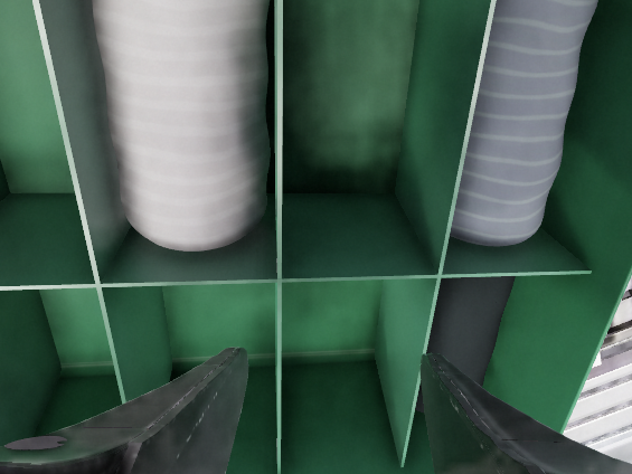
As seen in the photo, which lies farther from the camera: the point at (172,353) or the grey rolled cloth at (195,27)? point at (172,353)
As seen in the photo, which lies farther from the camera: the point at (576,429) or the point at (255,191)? point at (576,429)
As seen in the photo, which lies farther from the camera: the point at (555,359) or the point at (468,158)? point at (555,359)
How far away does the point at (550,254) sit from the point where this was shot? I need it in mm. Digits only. 189
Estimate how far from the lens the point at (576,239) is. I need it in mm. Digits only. 186
